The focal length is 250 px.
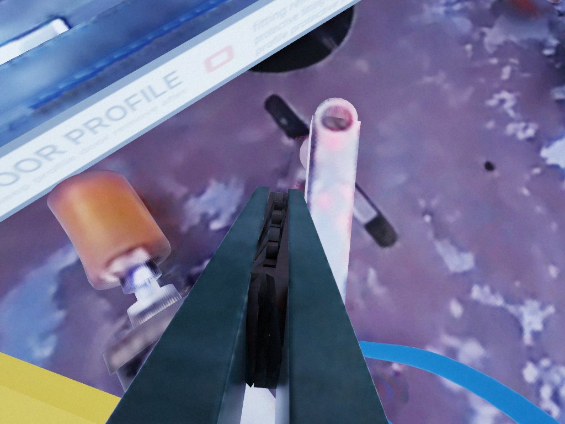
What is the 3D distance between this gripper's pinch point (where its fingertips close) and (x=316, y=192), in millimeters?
17

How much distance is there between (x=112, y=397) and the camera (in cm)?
9.9

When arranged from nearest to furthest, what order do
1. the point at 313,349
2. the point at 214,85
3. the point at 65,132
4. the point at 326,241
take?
the point at 313,349 < the point at 326,241 < the point at 65,132 < the point at 214,85

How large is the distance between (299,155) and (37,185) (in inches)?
4.73

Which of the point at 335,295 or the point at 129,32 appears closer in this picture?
the point at 335,295

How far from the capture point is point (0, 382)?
8.8 centimetres

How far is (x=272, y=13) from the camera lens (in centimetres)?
11.5

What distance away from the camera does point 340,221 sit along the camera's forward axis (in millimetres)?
76

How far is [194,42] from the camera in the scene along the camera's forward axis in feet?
0.34

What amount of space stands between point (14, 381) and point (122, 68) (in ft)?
0.40

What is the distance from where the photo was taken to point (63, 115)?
94mm

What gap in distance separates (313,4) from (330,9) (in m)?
0.02

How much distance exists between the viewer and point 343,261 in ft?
0.23

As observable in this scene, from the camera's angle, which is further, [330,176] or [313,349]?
[330,176]

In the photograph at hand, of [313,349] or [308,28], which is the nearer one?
[313,349]

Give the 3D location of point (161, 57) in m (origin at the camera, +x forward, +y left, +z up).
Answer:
(0.099, 0.048, 0.062)

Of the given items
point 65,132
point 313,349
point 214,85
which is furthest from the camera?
point 214,85

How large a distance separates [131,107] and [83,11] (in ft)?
0.11

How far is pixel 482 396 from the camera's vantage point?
0.211 feet

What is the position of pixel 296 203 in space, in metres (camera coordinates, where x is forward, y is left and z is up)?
(0.063, -0.004, 0.002)

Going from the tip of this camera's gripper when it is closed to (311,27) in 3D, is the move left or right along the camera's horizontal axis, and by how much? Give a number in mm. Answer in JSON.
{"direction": "right", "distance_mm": 18}

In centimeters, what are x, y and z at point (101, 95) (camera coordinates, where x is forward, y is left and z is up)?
(9.6, 7.0, 4.5)

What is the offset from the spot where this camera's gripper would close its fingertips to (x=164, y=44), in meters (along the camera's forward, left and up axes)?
(0.020, 0.045, 0.071)

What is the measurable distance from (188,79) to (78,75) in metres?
0.04

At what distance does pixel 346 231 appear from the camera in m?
0.07

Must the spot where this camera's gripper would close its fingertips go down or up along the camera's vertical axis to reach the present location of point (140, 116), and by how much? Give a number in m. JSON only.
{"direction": "up", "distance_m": 0.049}

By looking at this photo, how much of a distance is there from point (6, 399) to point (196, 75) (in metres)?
0.14
